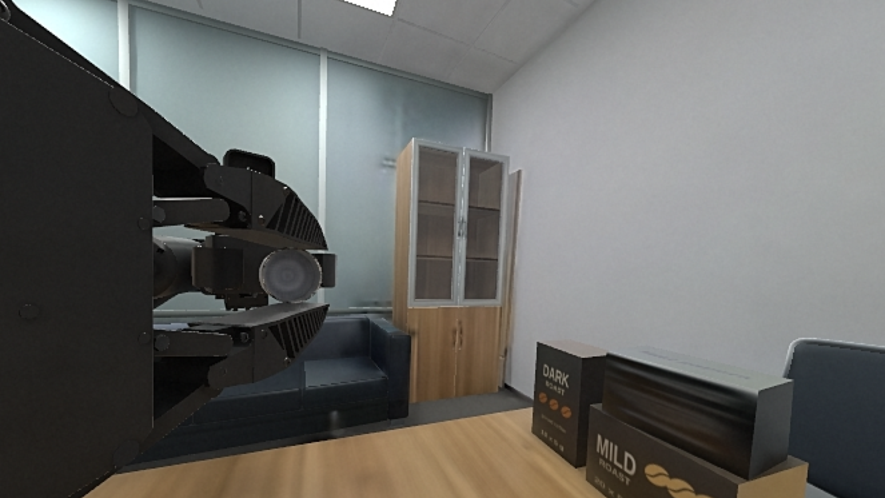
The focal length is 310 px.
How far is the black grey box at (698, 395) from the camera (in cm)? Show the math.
True size: about 9.8 cm
Endpoints: (686, 450), (707, 360)
Size in pixels = sqrt((707 - 686)^2 + (450 - 360)^2) = 92 px
Distance from the camera = focal length * true size / size in pixels = 310 * 9.8 / 92 = 33.0 cm
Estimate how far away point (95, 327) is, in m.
0.057
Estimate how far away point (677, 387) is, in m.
0.297
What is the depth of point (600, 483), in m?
0.372
